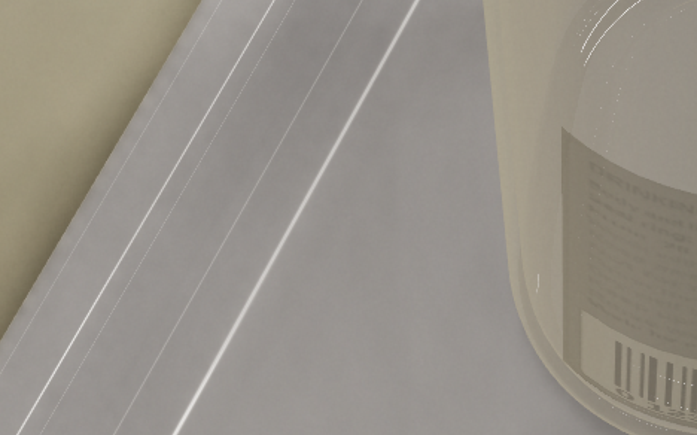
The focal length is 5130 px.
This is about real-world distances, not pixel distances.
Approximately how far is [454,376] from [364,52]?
37mm

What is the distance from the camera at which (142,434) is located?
505mm

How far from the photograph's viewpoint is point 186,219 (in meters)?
0.509

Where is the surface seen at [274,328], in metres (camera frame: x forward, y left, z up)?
(0.511, 0.007, -0.011)

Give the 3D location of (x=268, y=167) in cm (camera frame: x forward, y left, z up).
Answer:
(51.6, 0.8, 0.5)

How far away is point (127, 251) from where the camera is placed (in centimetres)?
50.5

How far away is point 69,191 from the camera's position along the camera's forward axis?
52.1 centimetres

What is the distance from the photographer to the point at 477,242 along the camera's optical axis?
0.515 meters

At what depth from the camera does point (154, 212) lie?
1.663 feet

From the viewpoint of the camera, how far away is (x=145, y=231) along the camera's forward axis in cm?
50.6

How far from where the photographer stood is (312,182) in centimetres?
51.7

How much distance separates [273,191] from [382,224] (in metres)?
0.011

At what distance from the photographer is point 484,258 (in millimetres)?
514

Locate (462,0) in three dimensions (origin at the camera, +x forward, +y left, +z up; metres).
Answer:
(0.527, -0.012, 0.022)

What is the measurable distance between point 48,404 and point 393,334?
36mm
